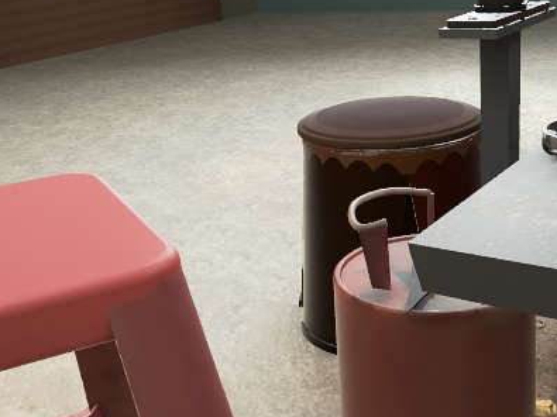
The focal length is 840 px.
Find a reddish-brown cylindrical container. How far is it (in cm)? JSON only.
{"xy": [430, 369], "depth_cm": 89.0}
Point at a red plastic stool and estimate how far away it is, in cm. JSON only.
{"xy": [154, 365], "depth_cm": 60.7}
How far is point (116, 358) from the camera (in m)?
0.974
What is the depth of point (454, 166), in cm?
134.2
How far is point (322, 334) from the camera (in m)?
1.458
